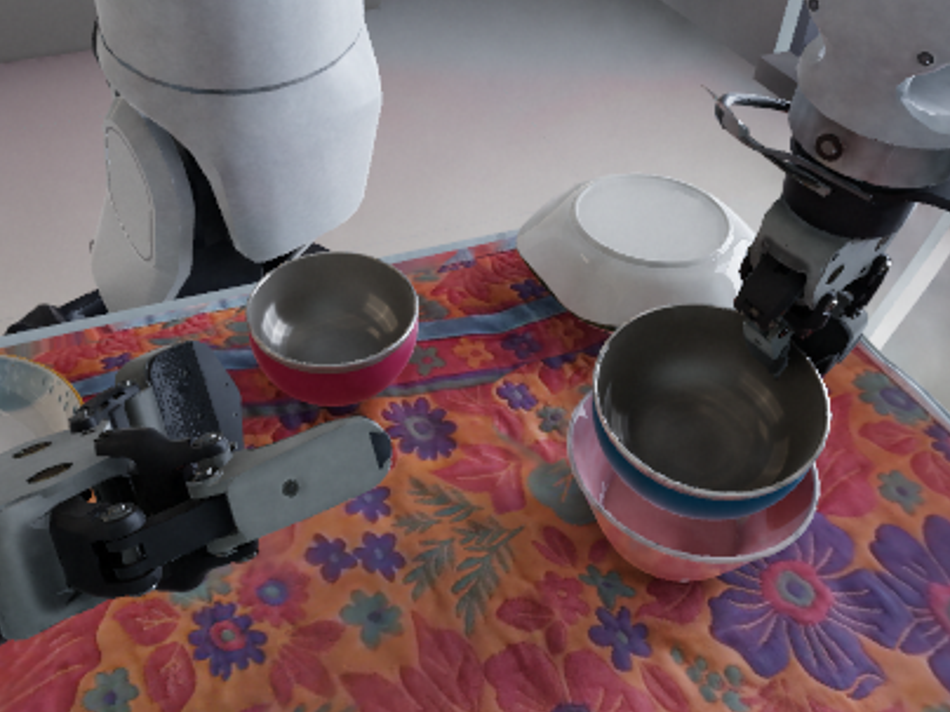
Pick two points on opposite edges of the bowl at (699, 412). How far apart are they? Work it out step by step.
True size ~ 12.4 cm
Edges: (593, 411), (829, 411)
Apparent size = 829 - 593 = 236 px
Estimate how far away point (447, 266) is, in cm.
76.3
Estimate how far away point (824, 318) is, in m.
0.43
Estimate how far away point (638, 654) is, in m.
0.49
